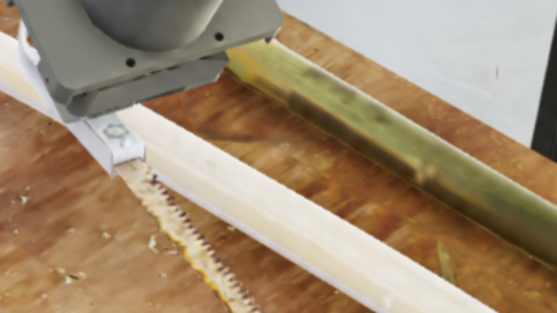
### What is the depth value of the point at <49, 259>, in mm? Reply in plain English.
The camera sees the point at <49, 259> at a depth of 956 mm.

### What is the depth value of the point at <66, 86>, in mm? Reply in plain English.
The camera sees the point at <66, 86> at a depth of 793 mm.

### What is the depth value of the saw seen at <117, 135>, in mm? Reply in plain English.
The camera sees the saw seen at <117, 135> at a depth of 886 mm.

### What is the depth value of the long pale pole seen at <230, 180>, in mm? Reply in plain English.
The camera sees the long pale pole seen at <230, 180> at a depth of 959 mm.

### What is the depth value of the point at <250, 155>, in mm? Reply in plain English.
The camera sees the point at <250, 155> at a depth of 1023 mm.

### What is the depth value of the point at <513, 54>, in mm? Reply in plain English.
The camera sees the point at <513, 54> at a depth of 2247 mm.

